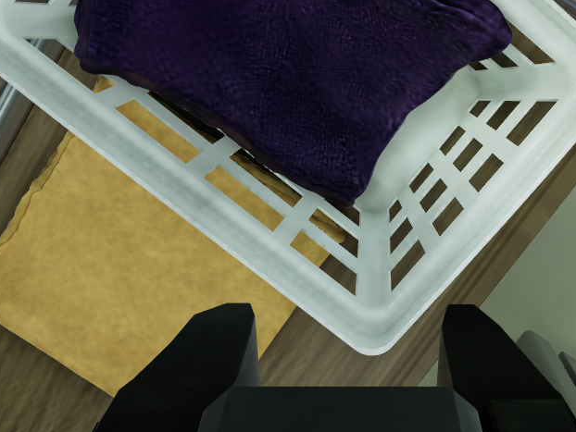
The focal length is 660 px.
The camera depth at the purple towel located at x=301, y=52 is 20.5 centimetres.
The segment joining the purple towel located at x=301, y=52 and point x=505, y=334 has a length of 11.7 centimetres.
The direct distance between point x=23, y=132 and point x=310, y=181 works out to 10.6 centimetres.
The z-distance from the camera to point x=120, y=226 is 23.8 centimetres.
In the real scene, point x=5, y=17 and point x=64, y=41 are separated by 1.7 centimetres, point to point.
